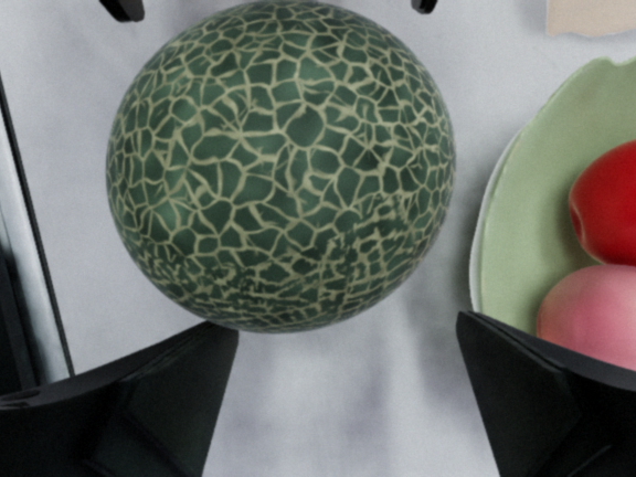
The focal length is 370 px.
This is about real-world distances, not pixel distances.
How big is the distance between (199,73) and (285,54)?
0.071 ft

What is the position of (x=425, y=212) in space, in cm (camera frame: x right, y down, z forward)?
(3.1, -0.7, 10.2)

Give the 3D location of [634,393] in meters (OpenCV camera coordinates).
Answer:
(0.053, 0.026, 0.058)

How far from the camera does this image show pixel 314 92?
88 millimetres

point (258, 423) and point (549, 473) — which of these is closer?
point (549, 473)

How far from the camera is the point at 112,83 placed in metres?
0.190

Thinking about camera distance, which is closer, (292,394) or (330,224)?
(330,224)

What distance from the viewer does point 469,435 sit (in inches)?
8.99

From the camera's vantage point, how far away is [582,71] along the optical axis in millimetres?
159

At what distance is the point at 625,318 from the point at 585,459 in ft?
0.433

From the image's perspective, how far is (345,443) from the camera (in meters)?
0.214

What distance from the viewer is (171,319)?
19.7 cm

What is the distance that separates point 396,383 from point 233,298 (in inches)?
6.09

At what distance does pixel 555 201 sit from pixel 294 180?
21.8cm

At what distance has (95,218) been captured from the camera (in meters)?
0.190

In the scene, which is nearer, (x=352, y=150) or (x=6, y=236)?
(x=352, y=150)

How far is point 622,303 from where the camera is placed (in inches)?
6.55
